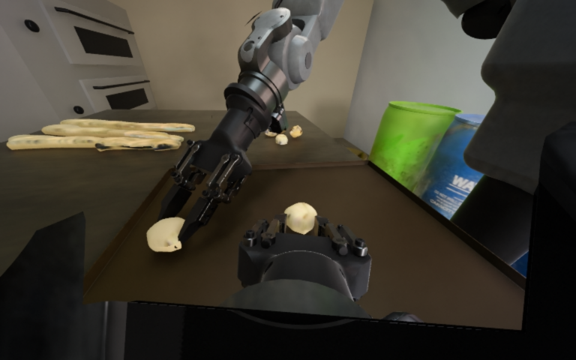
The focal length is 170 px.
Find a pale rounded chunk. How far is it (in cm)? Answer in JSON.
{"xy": [295, 216], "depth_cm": 21.0}
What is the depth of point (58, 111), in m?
1.05
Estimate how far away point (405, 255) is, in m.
0.22
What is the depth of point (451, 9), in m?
0.38
